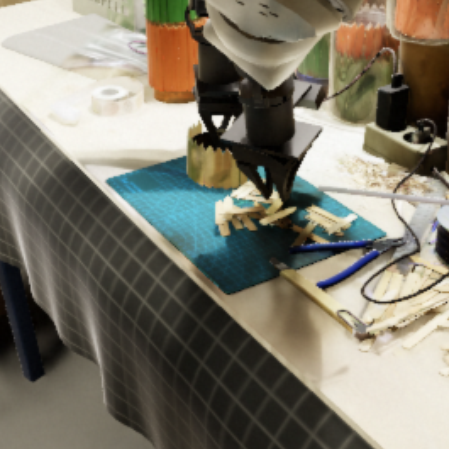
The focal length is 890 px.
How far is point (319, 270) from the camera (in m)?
1.00
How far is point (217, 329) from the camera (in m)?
0.95
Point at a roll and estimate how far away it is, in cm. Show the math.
Location: (102, 104)
Opposite edges: (54, 101), (143, 94)
Size in pixels = sqrt((143 - 54)^2 + (101 - 94)^2) = 89 px
True size ≈ 14.7 cm
Distance = focal length * true size / size in pixels = 890 * 14.7 / 89 = 147.0 cm
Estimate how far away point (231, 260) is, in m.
1.02
